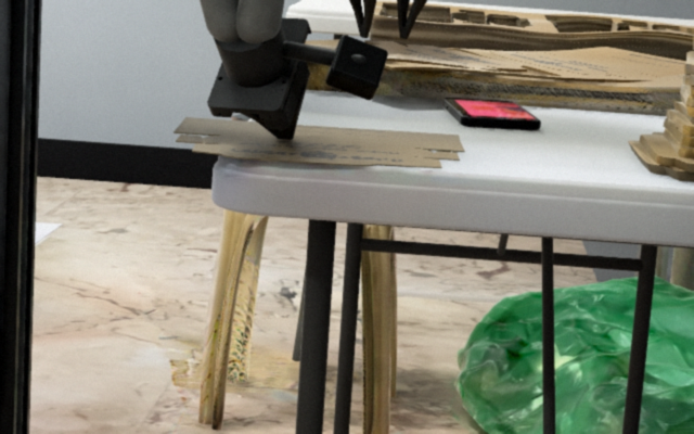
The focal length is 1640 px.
[INFO] the cream plastic stool located at x=233, y=290 vs the brown cardboard sheet located at x=603, y=64 closest: The brown cardboard sheet
[INFO] foreground pick, the spot at x=429, y=79 vs the single brown box blank located at x=371, y=140: The single brown box blank located at x=371, y=140
[INFO] closer to camera (the spot at x=591, y=343 vs the spot at x=548, y=296): The spot at x=548, y=296
[INFO] depth to the spot at x=270, y=88: 1.36 m
